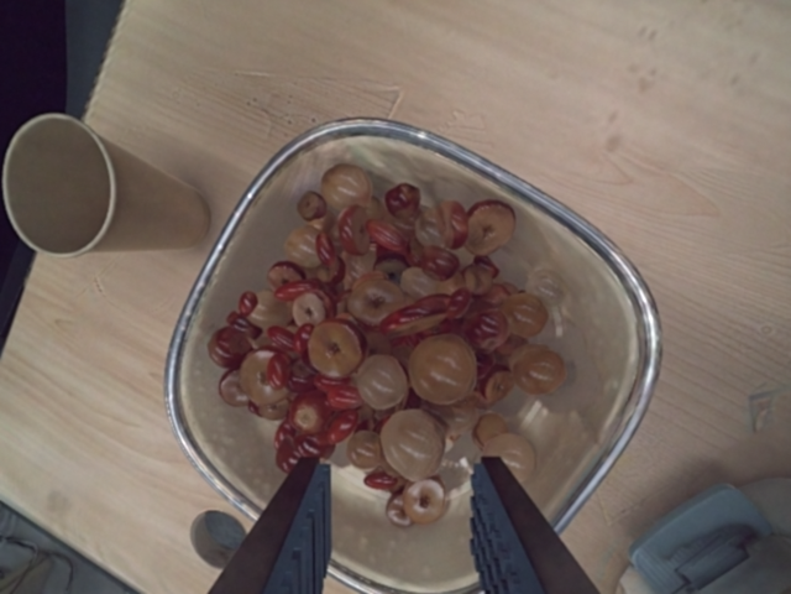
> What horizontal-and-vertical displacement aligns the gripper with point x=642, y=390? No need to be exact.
Needs 0.07 meters right and 0.02 meters up to point at point x=642, y=390.
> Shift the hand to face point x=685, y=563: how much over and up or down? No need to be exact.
Translate 0.17 meters right and 0.11 meters down.
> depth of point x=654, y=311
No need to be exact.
The camera is 0.09 meters from point x=654, y=311.
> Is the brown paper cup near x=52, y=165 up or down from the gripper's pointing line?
In the gripper's own frame, pointing straight at the brown paper cup near x=52, y=165 requires the gripper to move up.
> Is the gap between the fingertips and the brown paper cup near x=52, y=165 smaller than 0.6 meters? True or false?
true
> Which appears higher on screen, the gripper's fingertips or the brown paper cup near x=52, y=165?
In the frame, the brown paper cup near x=52, y=165 appears higher than the gripper's fingertips.
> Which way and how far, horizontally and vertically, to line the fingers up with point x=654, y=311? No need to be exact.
Shift 0.07 meters right and 0.05 meters up.
